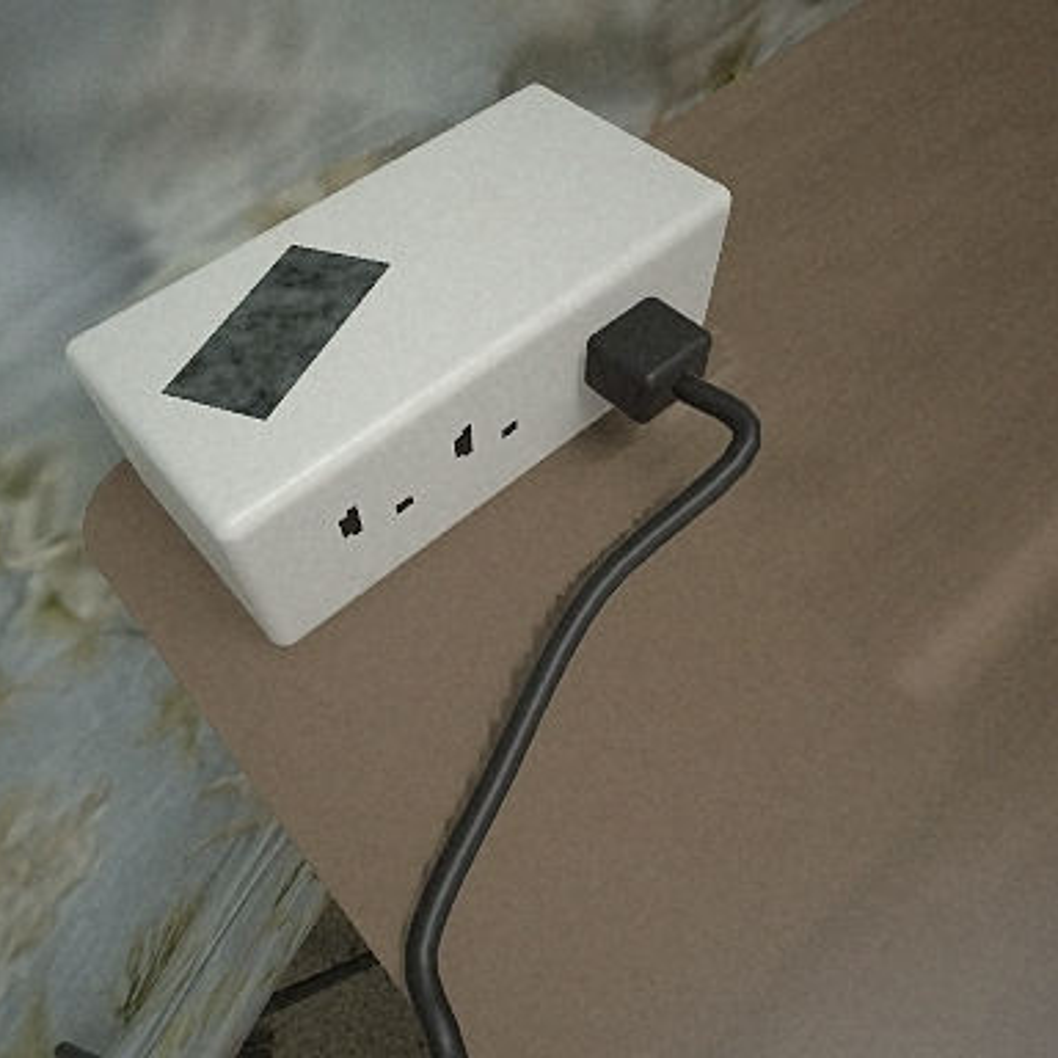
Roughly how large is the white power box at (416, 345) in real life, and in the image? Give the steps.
True span ≈ 13.8 cm
Endpoints: (162, 504), (696, 171)
Apparent span = √((696 - 162)² + (504 - 171)²) = 629 px
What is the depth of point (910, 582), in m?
0.191
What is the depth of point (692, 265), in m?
0.200
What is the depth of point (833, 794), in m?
0.167
